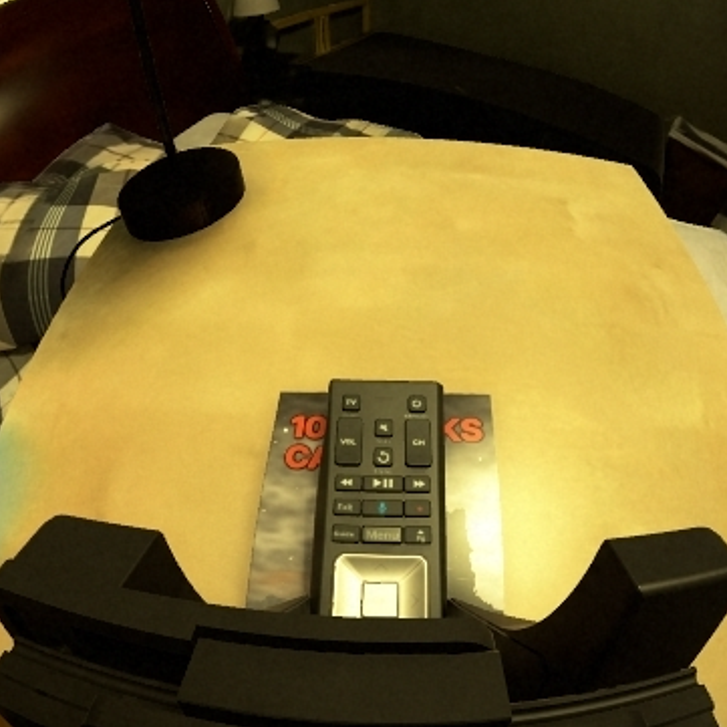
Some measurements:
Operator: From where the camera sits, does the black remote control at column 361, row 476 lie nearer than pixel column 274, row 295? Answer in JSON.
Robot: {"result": true}
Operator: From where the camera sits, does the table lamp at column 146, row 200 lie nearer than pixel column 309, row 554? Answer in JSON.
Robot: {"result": false}
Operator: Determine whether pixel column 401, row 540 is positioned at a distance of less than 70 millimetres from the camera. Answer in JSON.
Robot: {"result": false}
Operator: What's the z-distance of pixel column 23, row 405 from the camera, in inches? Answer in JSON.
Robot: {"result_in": 10.2}
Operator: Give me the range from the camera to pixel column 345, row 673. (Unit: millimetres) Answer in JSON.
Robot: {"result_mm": 34}
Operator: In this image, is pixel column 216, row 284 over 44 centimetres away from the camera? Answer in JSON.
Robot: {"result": false}
